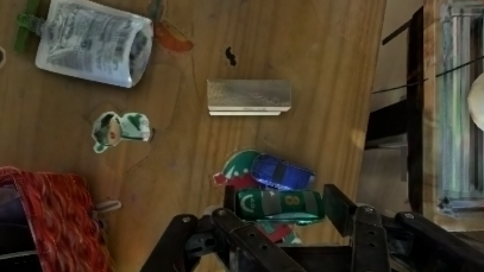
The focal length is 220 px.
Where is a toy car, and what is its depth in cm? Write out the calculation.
Position in the image: (312, 209)
Endpoints: (280, 190), (280, 224)
Span in pixels = 224 - 190 = 34 px
Actual span ≈ 2.5 cm
Depth = focal length × actual span / span in pixels = 220 × 2.5 / 34 = 16.2 cm
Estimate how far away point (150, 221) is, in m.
0.24
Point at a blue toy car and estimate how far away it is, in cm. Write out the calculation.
Position in the image: (263, 166)
Endpoints: (252, 164), (312, 184)
Span in pixels = √((312 - 252)² + (184 - 164)²) = 63 px
Actual span ≈ 6.5 cm
Depth = focal length × actual span / span in pixels = 220 × 6.5 / 63 = 22.7 cm
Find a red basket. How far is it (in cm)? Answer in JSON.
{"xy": [52, 234], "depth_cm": 16.7}
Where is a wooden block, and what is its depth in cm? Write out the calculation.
Position in the image: (275, 88)
Endpoints: (208, 95), (291, 95)
Span in pixels = 291 - 208 = 83 px
Actual span ≈ 7.5 cm
Depth = focal length × actual span / span in pixels = 220 × 7.5 / 83 = 19.9 cm
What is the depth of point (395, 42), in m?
1.21
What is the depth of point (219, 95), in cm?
19.6
